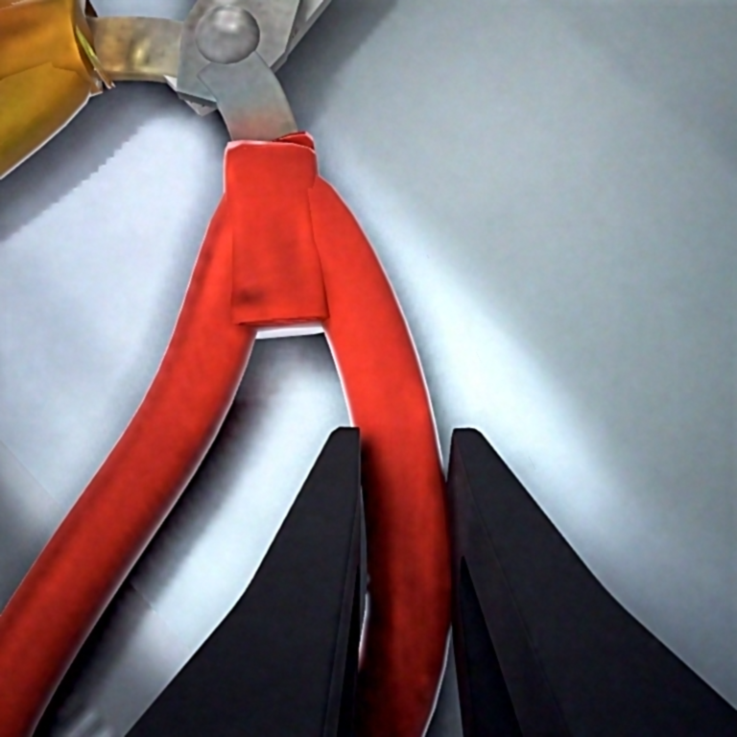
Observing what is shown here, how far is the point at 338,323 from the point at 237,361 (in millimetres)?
14

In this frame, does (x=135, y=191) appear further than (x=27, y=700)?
Yes

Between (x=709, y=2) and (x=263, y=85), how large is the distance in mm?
74

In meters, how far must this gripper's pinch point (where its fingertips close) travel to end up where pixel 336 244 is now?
0.029

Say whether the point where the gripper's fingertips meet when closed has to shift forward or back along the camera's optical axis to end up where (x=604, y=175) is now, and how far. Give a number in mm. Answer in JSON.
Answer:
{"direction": "forward", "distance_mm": 17}

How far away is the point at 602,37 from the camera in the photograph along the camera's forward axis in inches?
4.39

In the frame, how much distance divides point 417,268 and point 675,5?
0.202ft

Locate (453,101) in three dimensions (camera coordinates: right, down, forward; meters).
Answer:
(0.013, -0.041, 0.109)

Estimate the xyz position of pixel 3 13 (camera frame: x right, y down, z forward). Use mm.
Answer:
(-50, -48, 96)

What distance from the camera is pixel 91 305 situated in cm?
10.1

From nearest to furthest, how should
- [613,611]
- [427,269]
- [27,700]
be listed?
[613,611] < [27,700] < [427,269]

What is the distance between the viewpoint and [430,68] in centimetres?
11.0

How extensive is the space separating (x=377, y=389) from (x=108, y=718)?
0.178 ft

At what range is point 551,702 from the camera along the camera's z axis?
0.044 m

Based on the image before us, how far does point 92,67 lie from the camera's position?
99 mm

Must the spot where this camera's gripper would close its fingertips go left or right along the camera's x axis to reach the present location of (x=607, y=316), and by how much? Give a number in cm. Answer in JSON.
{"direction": "right", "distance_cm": 3.0}

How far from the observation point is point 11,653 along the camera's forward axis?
8.2 centimetres

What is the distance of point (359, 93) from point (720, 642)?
94 mm

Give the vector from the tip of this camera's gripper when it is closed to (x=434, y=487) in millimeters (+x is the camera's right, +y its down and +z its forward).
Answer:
(3, 3, -3)

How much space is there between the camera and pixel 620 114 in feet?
0.357

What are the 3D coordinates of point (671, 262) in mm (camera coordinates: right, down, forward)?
(45, -16, 104)

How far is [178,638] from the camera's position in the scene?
0.301 feet

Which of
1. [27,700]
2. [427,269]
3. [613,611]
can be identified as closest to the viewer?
[613,611]

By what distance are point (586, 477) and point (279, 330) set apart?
47 mm

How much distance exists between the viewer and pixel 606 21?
11.2cm

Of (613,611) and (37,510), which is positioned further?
(37,510)

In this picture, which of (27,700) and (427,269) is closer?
(27,700)
